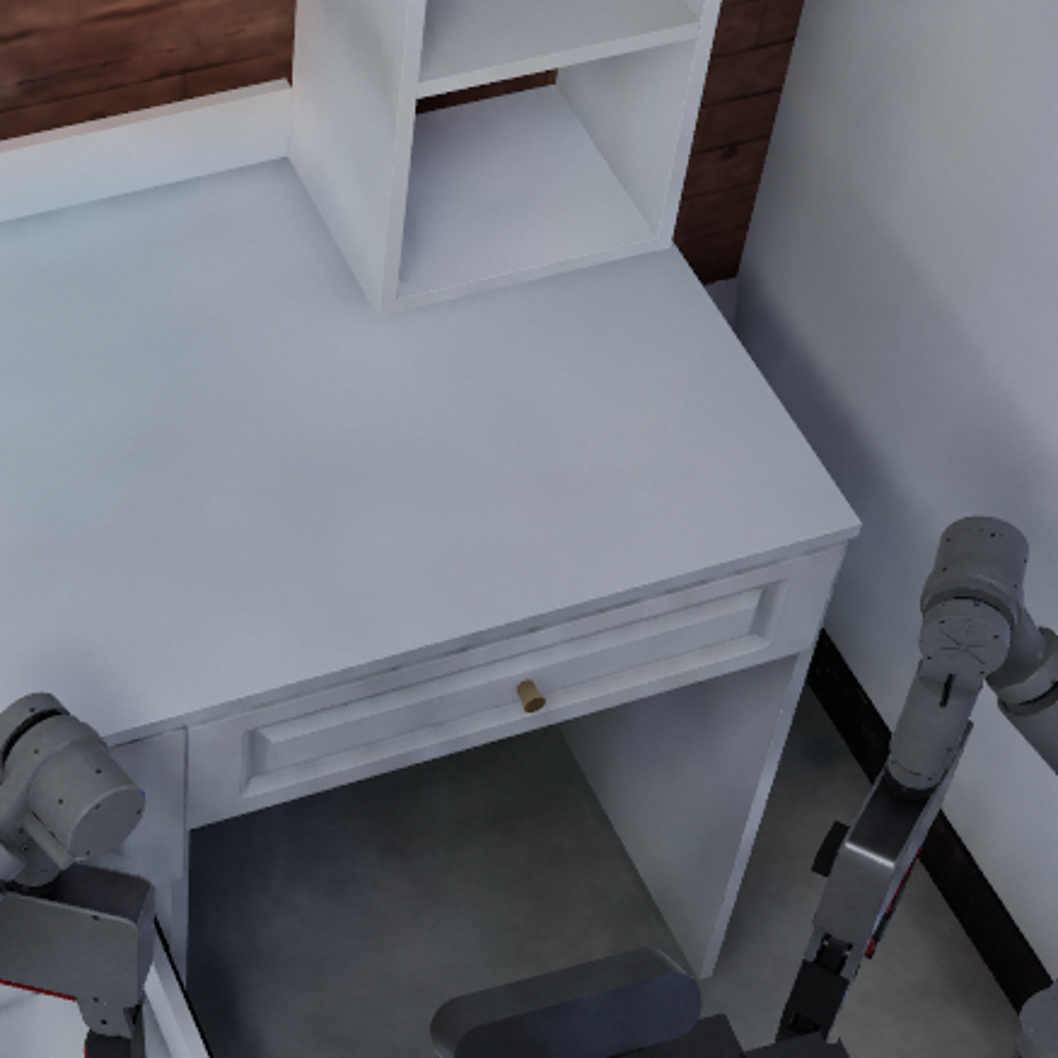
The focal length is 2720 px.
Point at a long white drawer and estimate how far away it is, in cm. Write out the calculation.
Pixel: (356, 718)
Endpoints: (183, 778), (828, 594)
Size in the image = sqrt((828 - 183)**2 + (778 - 594)**2) = 671 px
Real size ~ 59.6 cm
Distance from the camera = focal length * real size / size in the image = 2720 * 59.6 / 671 = 241.6 cm
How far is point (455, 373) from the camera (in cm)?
239.2
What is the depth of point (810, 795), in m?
3.075
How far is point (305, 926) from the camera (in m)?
2.938
